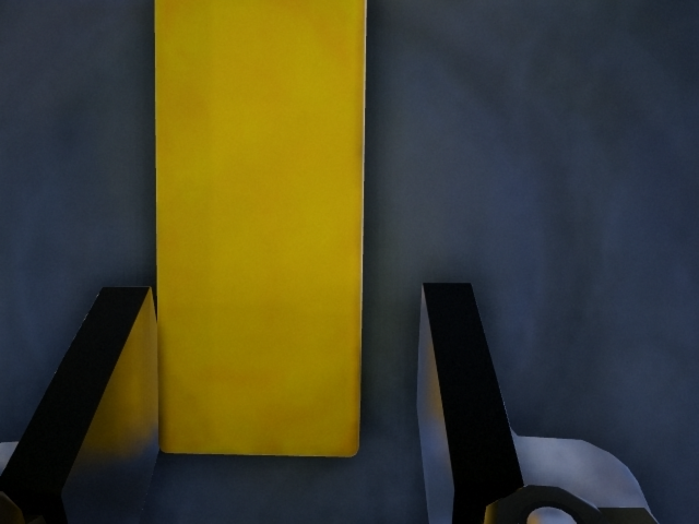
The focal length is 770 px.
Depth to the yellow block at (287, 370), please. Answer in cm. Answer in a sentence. Measured from the camera, the yellow block at (287, 370) is 10 centimetres away.
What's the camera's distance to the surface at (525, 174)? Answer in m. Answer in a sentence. The surface at (525, 174) appears at a camera distance of 0.12 metres.
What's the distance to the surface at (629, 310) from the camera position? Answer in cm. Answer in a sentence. The estimated depth of the surface at (629, 310) from the camera is 12 centimetres.
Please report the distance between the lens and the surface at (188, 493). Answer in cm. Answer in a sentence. The distance from the camera to the surface at (188, 493) is 13 centimetres.
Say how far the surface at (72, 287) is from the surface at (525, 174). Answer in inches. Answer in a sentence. The actual distance between the surface at (72, 287) and the surface at (525, 174) is close to 3 inches.
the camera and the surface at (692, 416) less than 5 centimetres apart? No
